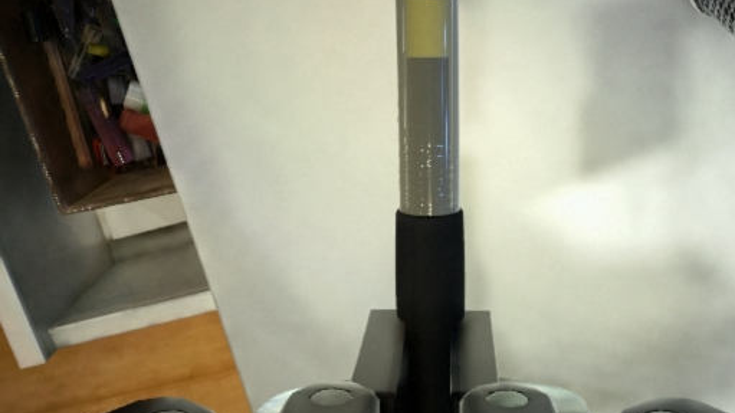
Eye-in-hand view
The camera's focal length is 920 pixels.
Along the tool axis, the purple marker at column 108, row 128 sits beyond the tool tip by 0.380 m.
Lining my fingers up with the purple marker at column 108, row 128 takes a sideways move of 0.197 m to the left.
